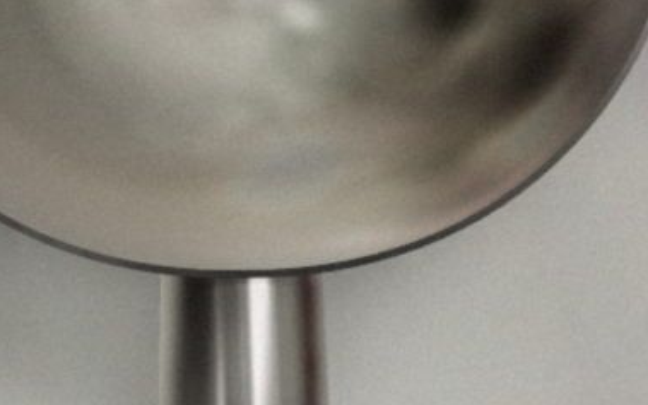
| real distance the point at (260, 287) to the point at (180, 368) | 11 mm |
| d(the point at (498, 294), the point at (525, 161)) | 59 mm |
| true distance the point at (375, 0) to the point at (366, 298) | 43 mm |
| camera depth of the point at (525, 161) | 150 mm |
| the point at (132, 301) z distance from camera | 197 mm |
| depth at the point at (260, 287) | 139 mm |
